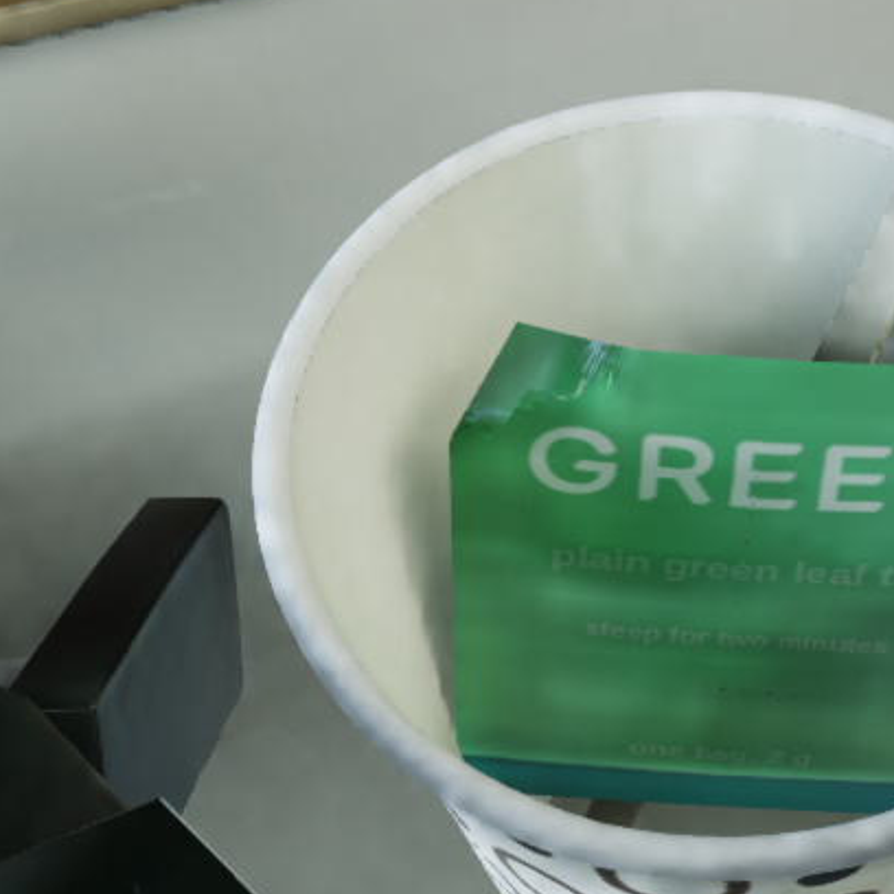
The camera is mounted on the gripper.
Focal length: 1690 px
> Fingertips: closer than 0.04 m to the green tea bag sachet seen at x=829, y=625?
Yes.
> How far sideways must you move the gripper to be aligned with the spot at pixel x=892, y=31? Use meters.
The left/right gap between the gripper fingers and the spot at pixel x=892, y=31 measures 0.044 m to the right.
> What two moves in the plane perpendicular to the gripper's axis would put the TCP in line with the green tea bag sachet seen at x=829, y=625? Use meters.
The in-plane displacement from the gripper axis to the green tea bag sachet seen at x=829, y=625 amounts to 0.015 m to the right and 0.015 m down.
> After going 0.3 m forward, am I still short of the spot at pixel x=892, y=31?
No.
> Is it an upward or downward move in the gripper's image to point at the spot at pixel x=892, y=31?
As shown by the wrist cam, the gripper reaches the spot at pixel x=892, y=31 in aim by moving up.
